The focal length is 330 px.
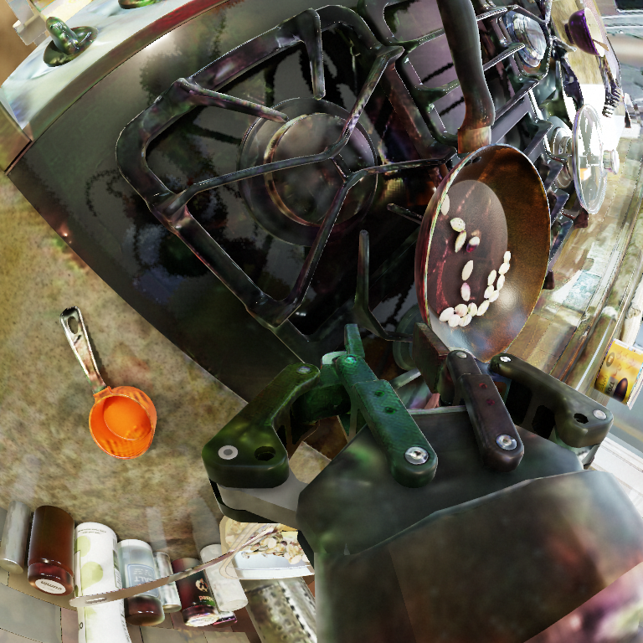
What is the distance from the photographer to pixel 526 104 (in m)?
0.30

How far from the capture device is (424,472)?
68mm

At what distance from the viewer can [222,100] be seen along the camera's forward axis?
15.3 cm

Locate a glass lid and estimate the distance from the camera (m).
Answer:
[590, 132], 0.319 m

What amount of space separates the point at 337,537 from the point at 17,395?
0.29 meters

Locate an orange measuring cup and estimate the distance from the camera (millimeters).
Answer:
(114, 422), 228 millimeters

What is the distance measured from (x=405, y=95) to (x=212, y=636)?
651mm

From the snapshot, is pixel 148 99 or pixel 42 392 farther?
pixel 42 392

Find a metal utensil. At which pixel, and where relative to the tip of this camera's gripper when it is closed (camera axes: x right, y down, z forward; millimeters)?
[122, 594], offset (-192, 207, -11)

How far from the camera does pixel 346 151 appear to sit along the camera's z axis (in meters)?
0.22

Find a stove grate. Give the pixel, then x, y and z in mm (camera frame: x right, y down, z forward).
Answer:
(502,119), at (213, -237, 293)

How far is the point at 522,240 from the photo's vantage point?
30.2 centimetres

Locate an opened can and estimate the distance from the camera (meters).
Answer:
(621, 385), 0.311 meters

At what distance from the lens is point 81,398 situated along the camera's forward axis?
0.22 m

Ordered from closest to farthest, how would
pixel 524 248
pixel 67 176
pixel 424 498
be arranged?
1. pixel 424 498
2. pixel 67 176
3. pixel 524 248

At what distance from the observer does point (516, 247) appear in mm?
308

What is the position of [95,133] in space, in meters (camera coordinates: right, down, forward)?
(-0.156, -0.130, 0.163)

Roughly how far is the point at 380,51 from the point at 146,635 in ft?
2.04

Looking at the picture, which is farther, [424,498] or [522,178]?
[522,178]

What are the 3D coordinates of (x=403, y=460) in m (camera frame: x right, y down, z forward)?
(0.019, 0.033, 0.071)

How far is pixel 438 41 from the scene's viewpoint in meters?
0.25

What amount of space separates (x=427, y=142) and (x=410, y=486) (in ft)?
0.93

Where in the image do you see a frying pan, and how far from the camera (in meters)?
[482, 188], 0.264 meters
